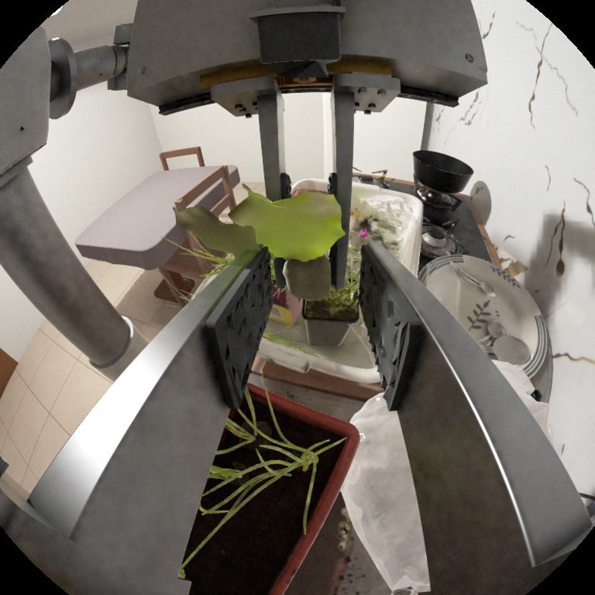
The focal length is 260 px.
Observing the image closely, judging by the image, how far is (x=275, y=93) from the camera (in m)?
0.084

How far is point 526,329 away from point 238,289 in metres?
0.476

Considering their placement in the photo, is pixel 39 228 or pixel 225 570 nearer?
pixel 225 570

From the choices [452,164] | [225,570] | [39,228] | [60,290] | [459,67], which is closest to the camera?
[459,67]

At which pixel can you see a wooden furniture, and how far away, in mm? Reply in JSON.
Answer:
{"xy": [201, 163], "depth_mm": 1625}

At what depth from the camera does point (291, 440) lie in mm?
234

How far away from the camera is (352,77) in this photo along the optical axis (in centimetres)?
7.4

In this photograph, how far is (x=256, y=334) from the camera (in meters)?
0.070

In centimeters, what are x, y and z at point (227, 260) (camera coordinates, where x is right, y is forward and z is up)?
(-9.3, 33.1, 4.9)

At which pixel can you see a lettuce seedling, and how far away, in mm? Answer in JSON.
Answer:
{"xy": [267, 221], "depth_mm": 82}

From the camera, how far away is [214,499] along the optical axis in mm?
192

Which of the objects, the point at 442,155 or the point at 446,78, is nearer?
the point at 446,78

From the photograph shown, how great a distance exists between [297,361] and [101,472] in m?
0.247

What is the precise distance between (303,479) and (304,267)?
0.219 m

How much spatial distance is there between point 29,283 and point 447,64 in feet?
1.867

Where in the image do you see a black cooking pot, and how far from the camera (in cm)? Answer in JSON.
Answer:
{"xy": [447, 177], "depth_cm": 56.8}

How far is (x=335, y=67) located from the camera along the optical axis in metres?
0.073

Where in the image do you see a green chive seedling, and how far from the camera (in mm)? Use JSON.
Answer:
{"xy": [299, 456], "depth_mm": 219}

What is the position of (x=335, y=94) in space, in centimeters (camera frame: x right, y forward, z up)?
(1.5, 8.3, 8.3)

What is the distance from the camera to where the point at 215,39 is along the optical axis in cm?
6.5

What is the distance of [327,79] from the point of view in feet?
0.280
